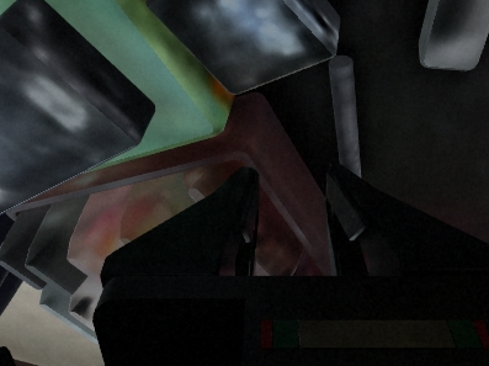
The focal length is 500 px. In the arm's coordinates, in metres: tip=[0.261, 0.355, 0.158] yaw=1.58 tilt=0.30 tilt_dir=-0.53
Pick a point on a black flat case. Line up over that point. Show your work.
Black flat case: at (12, 109)
Going straight down, the gripper lands at: (313, 65)
Error right in the image ≈ -0.099 m
Error up in the image ≈ 0.013 m (measured parallel to the ground, though from here the point appears below the landing spot)
Image right, in the arm's axes = (cos(yaw), sin(yaw)) = (cos(1.58), sin(1.58)) = (-0.009, 1.000)
Image up, in the arm's axes = (-sin(yaw), cos(yaw)) = (-1.000, -0.009)
Move = error right * image right + error up * image up = -0.099 * (-0.009, 1.000) + 0.013 * (-1.000, -0.009) = (-0.012, -0.099) m
New position = tip + move = (0.261, 0.355) + (-0.012, -0.099) = (0.249, 0.256) m
Distance to move = sqrt((-0.012)^2 + (-0.099)^2) = 0.100 m
Lined up before the move (within 0.02 m)? 0.100 >= 0.02, so no
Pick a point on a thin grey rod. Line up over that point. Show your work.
Thin grey rod: at (345, 113)
Going straight down, the gripper lands at: (313, 65)
Error right in the image ≈ 0.015 m
Error up in the image ≈ -0.016 m
Image right, in the arm's axes = (cos(yaw), sin(yaw)) = (cos(1.58), sin(1.58)) = (-0.009, 1.000)
Image up, in the arm's axes = (-sin(yaw), cos(yaw)) = (-1.000, -0.009)
Move = error right * image right + error up * image up = 0.015 * (-0.009, 1.000) + (-0.016) * (-1.000, -0.009) = (0.016, 0.015) m
New position = tip + move = (0.261, 0.355) + (0.016, 0.015) = (0.277, 0.370) m
Distance to move = sqrt(0.016^2 + 0.015^2) = 0.022 m
Lined up before the move (within 0.02 m)? 0.022 >= 0.02, so no
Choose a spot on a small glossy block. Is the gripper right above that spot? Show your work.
Small glossy block: at (214, 11)
Going straight down, the gripper lands at: (313, 65)
Error right in the image ≈ -0.032 m
Error up in the image ≈ 0.039 m
Image right, in the arm's axes = (cos(yaw), sin(yaw)) = (cos(1.58), sin(1.58)) = (-0.009, 1.000)
Image up, in the arm's axes = (-sin(yaw), cos(yaw)) = (-1.000, -0.009)
Move = error right * image right + error up * image up = -0.032 * (-0.009, 1.000) + 0.039 * (-1.000, -0.009) = (-0.039, -0.032) m
New position = tip + move = (0.261, 0.355) + (-0.039, -0.032) = (0.222, 0.323) m
Distance to move = sqrt((-0.039)^2 + (-0.032)^2) = 0.050 m
Lined up (within 0.02 m)? 0.050 >= 0.02, so no
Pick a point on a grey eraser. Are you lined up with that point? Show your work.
Grey eraser: at (460, 4)
Going straight down, the gripper lands at: (313, 65)
Error right in the image ≈ 0.048 m
Error up in the image ≈ 0.040 m
Image right, in the arm's axes = (cos(yaw), sin(yaw)) = (cos(1.58), sin(1.58)) = (-0.009, 1.000)
Image up, in the arm's axes = (-sin(yaw), cos(yaw)) = (-1.000, -0.009)
Move = error right * image right + error up * image up = 0.048 * (-0.009, 1.000) + 0.040 * (-1.000, -0.009) = (-0.040, 0.048) m
New position = tip + move = (0.261, 0.355) + (-0.040, 0.048) = (0.221, 0.403) m
Distance to move = sqrt((-0.040)^2 + 0.048^2) = 0.062 m
Lined up (within 0.02 m)? 0.062 >= 0.02, so no
